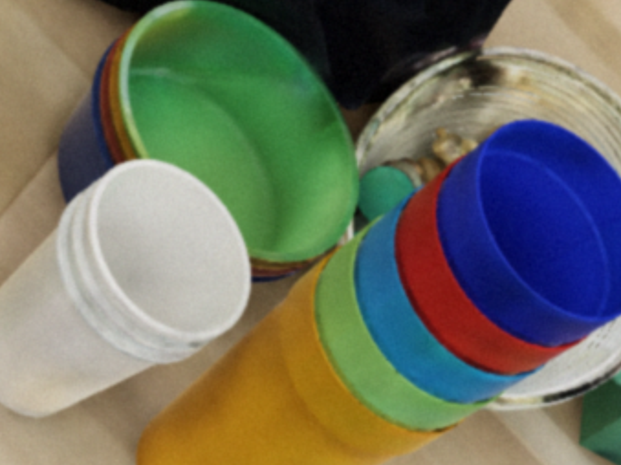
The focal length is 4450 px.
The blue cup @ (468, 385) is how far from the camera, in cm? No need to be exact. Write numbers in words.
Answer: one hundred seventy-eight centimetres
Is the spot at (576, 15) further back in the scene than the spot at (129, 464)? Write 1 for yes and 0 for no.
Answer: 1
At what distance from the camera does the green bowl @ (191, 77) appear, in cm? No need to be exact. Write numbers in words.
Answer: two hundred centimetres
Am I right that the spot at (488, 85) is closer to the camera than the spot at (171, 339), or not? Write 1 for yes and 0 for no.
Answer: 0
